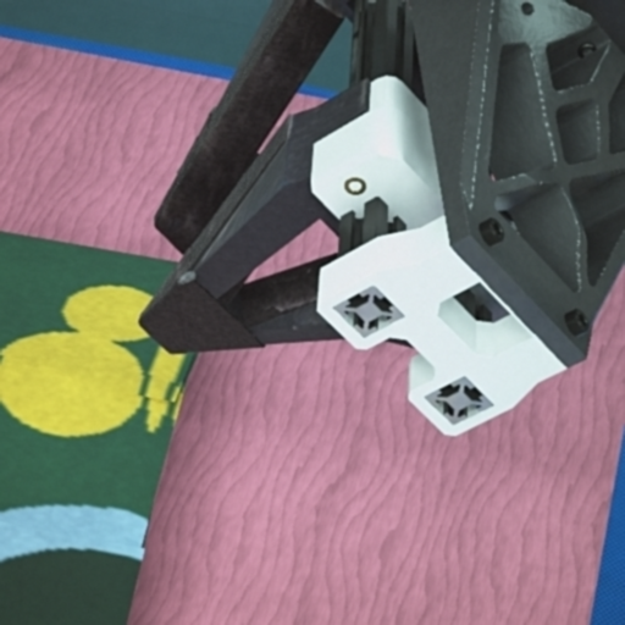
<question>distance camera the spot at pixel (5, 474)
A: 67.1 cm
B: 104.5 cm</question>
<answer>A</answer>
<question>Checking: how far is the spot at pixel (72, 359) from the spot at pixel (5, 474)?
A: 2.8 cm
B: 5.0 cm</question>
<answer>B</answer>
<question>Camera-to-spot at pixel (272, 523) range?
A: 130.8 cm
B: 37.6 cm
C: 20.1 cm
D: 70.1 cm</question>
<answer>D</answer>
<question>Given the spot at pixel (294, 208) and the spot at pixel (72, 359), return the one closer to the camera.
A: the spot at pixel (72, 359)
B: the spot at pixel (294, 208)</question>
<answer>B</answer>
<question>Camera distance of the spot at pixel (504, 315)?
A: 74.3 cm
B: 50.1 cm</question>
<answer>B</answer>
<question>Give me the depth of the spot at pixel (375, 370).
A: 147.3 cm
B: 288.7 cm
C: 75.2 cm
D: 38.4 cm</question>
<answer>C</answer>
